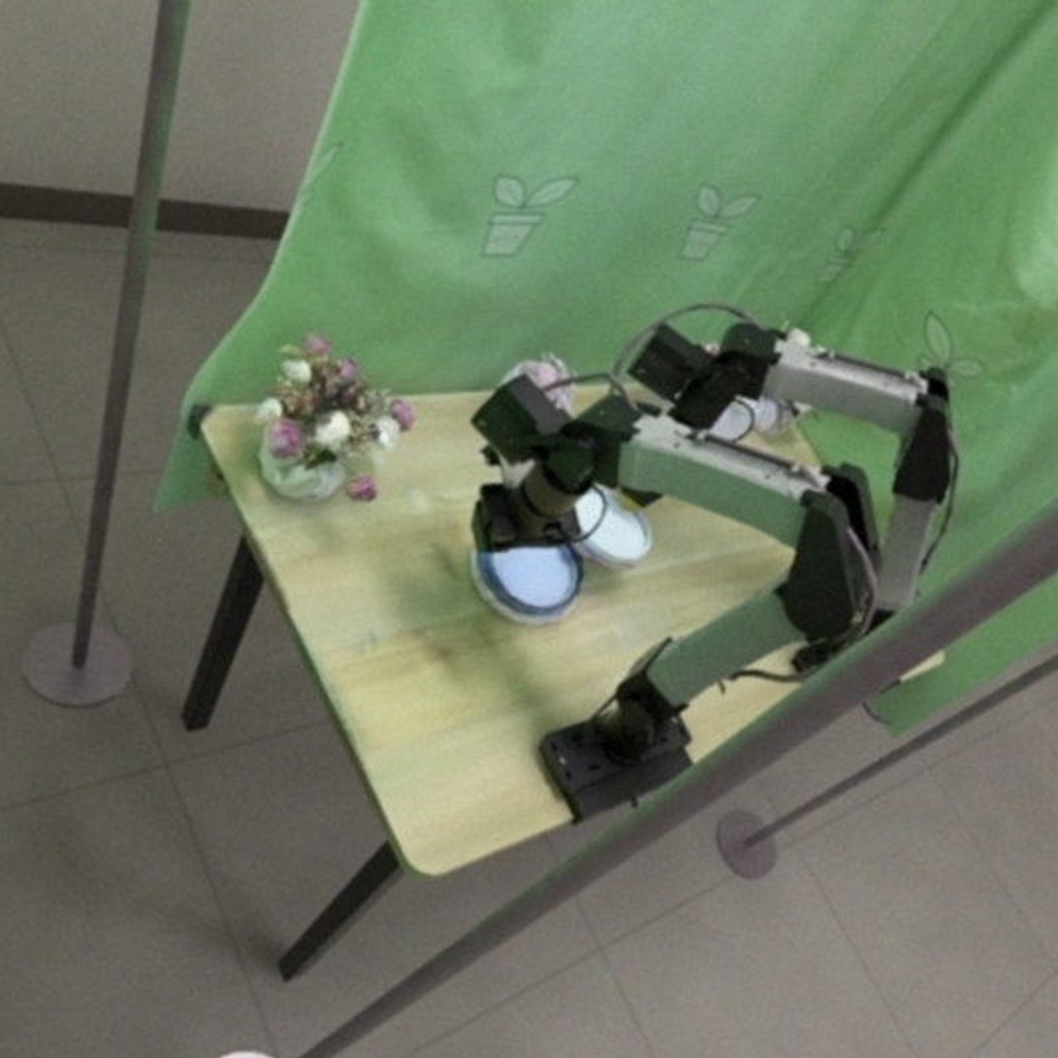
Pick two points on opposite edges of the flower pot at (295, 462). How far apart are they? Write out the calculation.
True size ≈ 17.0 cm
Edge pixels: (292, 496), (357, 362)
Size in the image = sqrt((357 - 292)^2 + (496 - 362)^2) = 149 px
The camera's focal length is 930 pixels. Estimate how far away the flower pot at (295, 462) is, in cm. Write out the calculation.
Distance from the camera = focal length * true size / size in the image = 930 * 17.0 / 149 = 106.1 cm
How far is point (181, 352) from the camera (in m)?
2.01
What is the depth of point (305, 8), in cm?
189.2
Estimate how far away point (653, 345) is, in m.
1.08
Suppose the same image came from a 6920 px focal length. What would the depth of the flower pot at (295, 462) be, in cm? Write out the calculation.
Distance from the camera = focal length * true size / size in the image = 6920 * 17.0 / 149 = 789.5 cm
